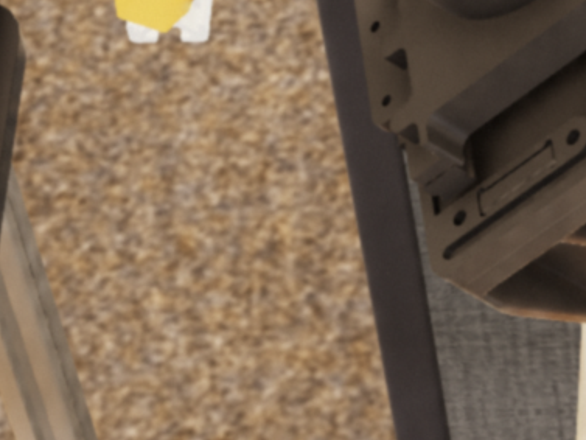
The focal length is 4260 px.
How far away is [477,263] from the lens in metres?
0.821

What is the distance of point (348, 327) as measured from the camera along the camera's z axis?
5.356 ft

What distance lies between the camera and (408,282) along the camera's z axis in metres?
1.461

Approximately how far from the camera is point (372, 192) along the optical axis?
1.425 metres

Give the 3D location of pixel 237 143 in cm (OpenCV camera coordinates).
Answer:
(-2.2, -3.0, 169.1)

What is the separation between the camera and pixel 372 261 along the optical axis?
1.454 metres

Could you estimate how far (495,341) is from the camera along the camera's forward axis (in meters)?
1.489

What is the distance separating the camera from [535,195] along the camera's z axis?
32.17 inches

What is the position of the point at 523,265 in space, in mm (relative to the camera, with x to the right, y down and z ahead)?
(44, 9, 823)

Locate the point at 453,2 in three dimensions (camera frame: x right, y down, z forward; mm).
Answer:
(31, -42, 816)

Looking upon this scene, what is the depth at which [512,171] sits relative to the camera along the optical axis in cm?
82.3

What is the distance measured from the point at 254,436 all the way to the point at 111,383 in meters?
0.062

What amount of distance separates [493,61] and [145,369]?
0.831m

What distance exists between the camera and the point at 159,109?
67.19 inches

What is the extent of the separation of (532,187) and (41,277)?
503 millimetres
